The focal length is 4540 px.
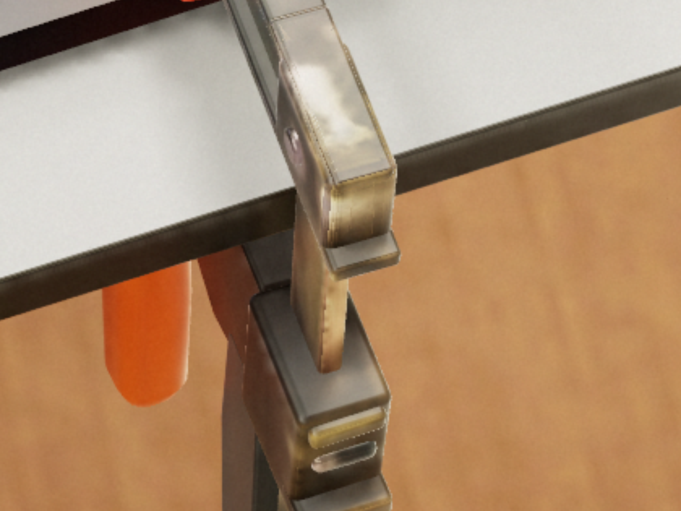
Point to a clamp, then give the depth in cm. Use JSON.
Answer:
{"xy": [289, 396], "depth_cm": 90.7}

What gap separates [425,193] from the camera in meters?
1.836

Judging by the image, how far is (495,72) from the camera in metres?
0.899

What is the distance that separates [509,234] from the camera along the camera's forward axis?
1829mm

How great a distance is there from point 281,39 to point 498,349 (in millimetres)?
962

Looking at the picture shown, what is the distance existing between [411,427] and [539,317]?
7.3 cm

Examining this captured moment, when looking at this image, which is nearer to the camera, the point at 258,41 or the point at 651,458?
the point at 258,41

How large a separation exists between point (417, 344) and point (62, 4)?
92.3 centimetres

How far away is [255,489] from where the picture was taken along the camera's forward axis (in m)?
0.986

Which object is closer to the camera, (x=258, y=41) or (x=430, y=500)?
(x=258, y=41)

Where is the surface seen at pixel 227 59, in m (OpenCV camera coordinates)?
(-0.022, -0.039, 0.896)

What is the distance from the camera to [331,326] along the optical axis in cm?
89.3

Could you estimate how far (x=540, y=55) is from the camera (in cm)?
90.2

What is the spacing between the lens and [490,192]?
1.838 metres

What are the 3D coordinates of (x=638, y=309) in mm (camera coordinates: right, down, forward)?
(119, 21, 1816)

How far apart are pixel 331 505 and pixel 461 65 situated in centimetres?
9.8

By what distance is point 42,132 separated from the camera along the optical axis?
34.80 inches
